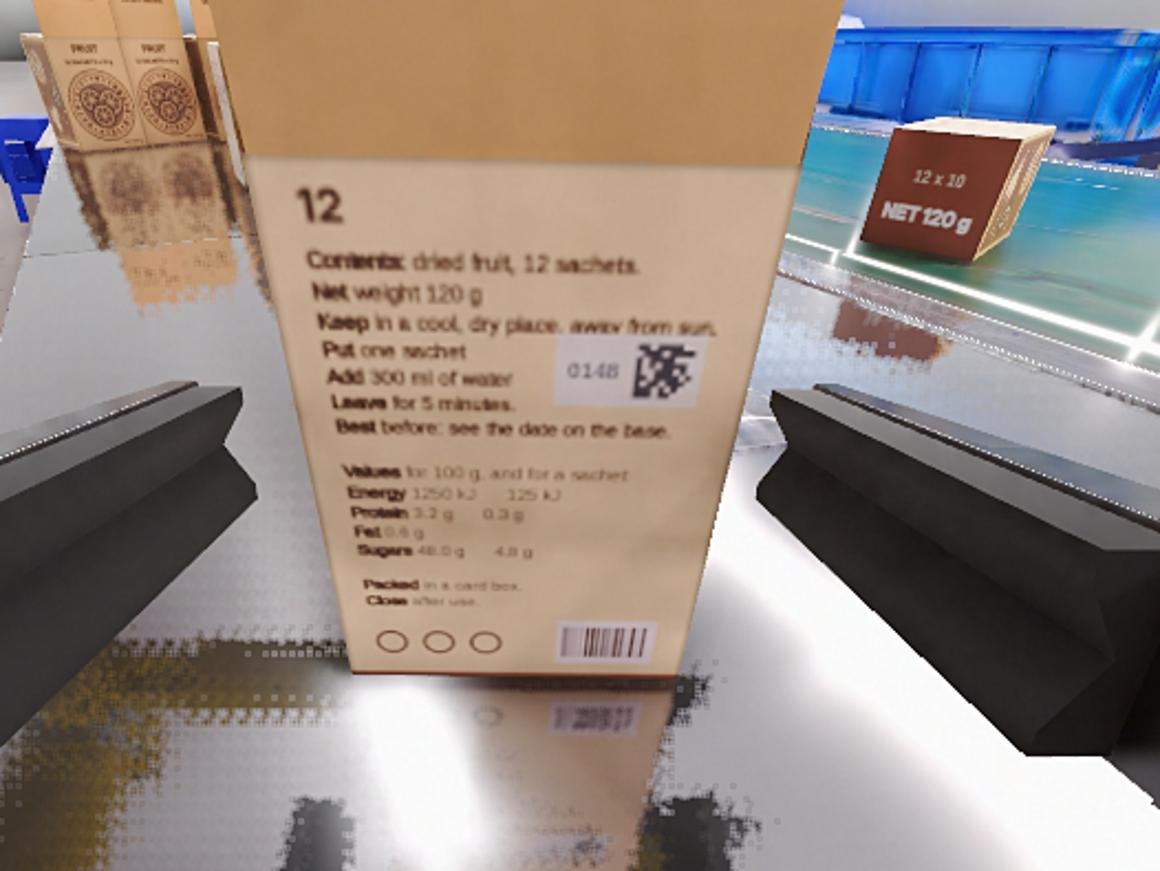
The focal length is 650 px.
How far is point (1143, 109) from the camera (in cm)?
90.6
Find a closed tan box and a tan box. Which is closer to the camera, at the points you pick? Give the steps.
Closed tan box: pixel (938, 175), depth ≈ 41.7 cm
Tan box: pixel (157, 65), depth ≈ 74.4 cm
Depths: 41.7 < 74.4
Closer: closed tan box
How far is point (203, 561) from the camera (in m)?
0.18
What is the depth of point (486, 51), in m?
0.08
